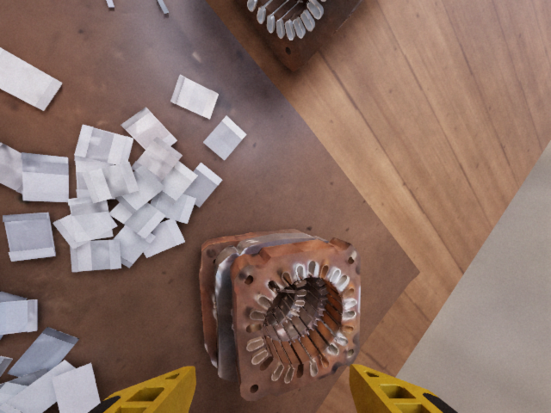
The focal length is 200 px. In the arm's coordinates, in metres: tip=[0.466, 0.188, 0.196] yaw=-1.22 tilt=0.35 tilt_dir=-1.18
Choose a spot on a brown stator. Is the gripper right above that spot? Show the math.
Brown stator: at (270, 358)
Where the gripper would land: (239, 287)
Gap right in the picture: about 0.012 m
Gap up in the picture: about -0.030 m
Picture right, in the arm's axes = (cos(yaw), sin(yaw)) = (cos(-1.22), sin(-1.22)) = (0.344, -0.939)
Picture up, in the arm's axes = (-sin(yaw), cos(yaw)) = (0.939, 0.344)
Move = gap right * picture right + gap up * picture up = 0.012 * (0.344, -0.939) + (-0.030) * (0.939, 0.344) = (-0.024, -0.022) m
Goal = tip + move = (0.466, 0.188) + (-0.024, -0.022) = (0.442, 0.166) m
Length of the move = sqrt((-0.024)^2 + (-0.022)^2) = 0.033 m
Lined up (within 0.02 m)? 0.033 >= 0.02, so no
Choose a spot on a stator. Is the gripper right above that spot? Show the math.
Stator: at (229, 255)
Where the gripper would land: (239, 287)
Gap right in the picture: about -0.016 m
Gap up in the picture: about 0.050 m
Picture right, in the arm's axes = (cos(yaw), sin(yaw)) = (cos(-1.22), sin(-1.22)) = (0.344, -0.939)
Picture up, in the arm's axes = (-sin(yaw), cos(yaw)) = (0.939, 0.344)
Move = gap right * picture right + gap up * picture up = -0.016 * (0.344, -0.939) + 0.050 * (0.939, 0.344) = (0.041, 0.032) m
Goal = tip + move = (0.466, 0.188) + (0.041, 0.032) = (0.507, 0.220) m
Length of the move = sqrt(0.041^2 + 0.032^2) = 0.052 m
Lined up (within 0.02 m)? 0.052 >= 0.02, so no
